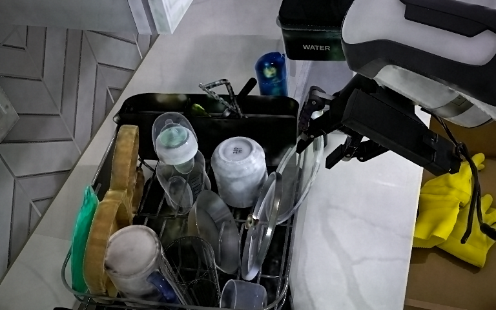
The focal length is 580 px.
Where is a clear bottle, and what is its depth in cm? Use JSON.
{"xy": [185, 181], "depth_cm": 87.4}
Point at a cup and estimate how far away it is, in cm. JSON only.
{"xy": [245, 175], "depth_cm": 85.3}
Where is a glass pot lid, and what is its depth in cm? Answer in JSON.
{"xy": [261, 220], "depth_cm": 79.3}
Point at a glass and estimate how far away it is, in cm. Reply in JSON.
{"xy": [189, 270], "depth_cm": 81.0}
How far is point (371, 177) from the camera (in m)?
0.99
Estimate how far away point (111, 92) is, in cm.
120.5
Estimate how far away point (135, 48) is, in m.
1.27
